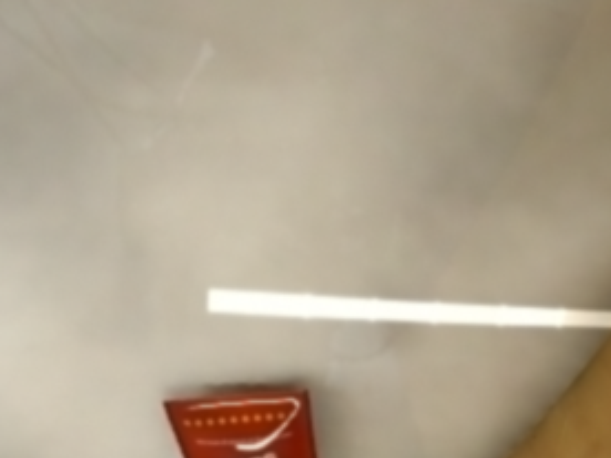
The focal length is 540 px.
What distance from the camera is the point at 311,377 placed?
132mm

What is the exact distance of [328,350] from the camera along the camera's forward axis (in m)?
0.129

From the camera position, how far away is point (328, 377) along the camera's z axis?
0.133 meters

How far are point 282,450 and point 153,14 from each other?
11.0 cm

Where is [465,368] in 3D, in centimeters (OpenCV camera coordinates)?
(4.3, 3.6, 13.5)

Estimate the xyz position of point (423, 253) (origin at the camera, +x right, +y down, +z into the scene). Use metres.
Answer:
(0.027, 0.005, 0.120)

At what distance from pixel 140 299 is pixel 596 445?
12.3 centimetres

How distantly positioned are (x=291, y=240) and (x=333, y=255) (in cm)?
1.0

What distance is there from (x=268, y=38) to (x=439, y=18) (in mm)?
33

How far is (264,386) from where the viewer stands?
13.2cm

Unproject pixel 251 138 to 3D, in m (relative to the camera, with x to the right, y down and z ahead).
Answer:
(-0.011, -0.018, 0.106)

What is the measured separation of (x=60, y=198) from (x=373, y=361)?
84 millimetres

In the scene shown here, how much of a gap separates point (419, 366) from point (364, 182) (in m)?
0.053

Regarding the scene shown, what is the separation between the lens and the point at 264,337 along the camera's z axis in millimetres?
126

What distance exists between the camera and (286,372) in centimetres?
13.1

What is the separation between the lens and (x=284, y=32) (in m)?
0.097

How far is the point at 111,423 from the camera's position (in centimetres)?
13.5

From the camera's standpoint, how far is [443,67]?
102 mm
